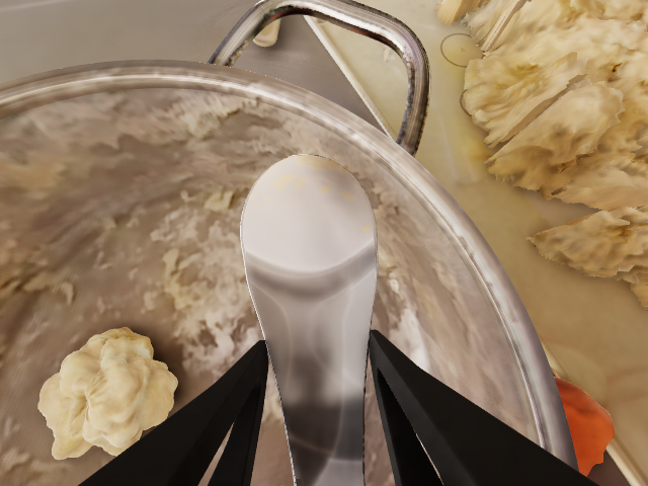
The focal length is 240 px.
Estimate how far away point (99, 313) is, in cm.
17.6
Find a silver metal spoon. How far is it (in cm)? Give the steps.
Location: (290, 268)
Endpoints: (259, 319), (371, 319)
Size in the image = 371 − 259 = 112 px
True size ≈ 5.0 cm
Depth = focal length × true size ÷ size in the image = 240 × 5.0 ÷ 112 = 10.7 cm
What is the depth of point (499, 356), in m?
0.10
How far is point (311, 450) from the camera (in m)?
0.09
